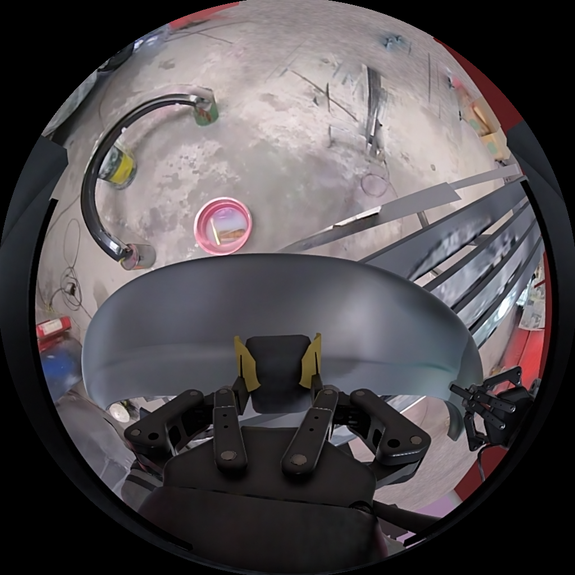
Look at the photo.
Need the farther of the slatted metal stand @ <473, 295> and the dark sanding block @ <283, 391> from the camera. slatted metal stand
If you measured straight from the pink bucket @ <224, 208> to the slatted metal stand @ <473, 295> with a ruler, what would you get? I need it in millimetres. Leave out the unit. 1055
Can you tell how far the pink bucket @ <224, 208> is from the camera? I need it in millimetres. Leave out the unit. 950
